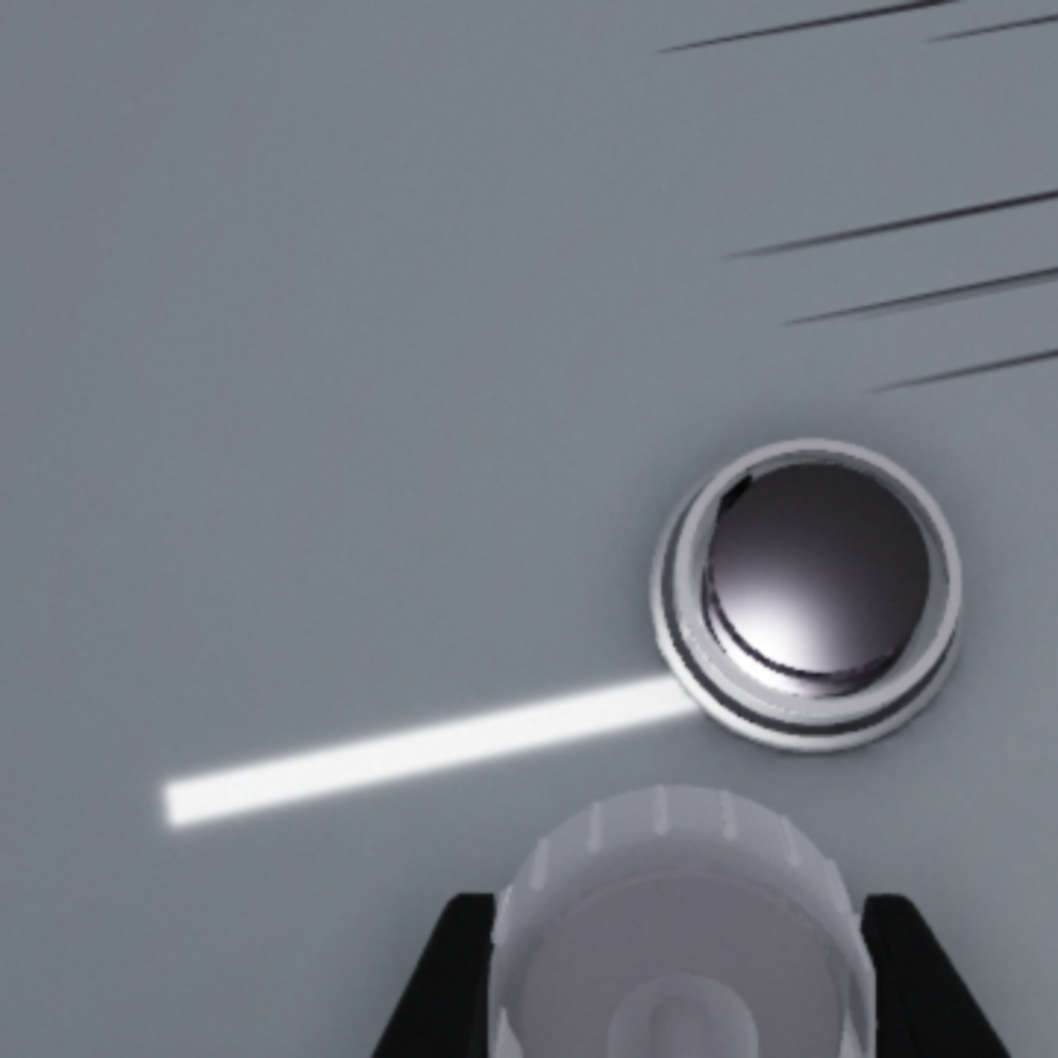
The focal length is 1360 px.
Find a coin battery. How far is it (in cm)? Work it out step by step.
Location: (844, 601)
Edges: (738, 491), (896, 649)
Size in pixels = √((896 − 738)² + (649 − 491)²) = 223 px
Real size ≈ 2.0 cm
Depth = focal length × real size / size in pixels = 1360 × 2.0 / 223 = 12.2 cm
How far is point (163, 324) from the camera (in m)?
0.14
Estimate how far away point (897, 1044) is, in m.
0.09
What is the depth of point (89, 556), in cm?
13.0
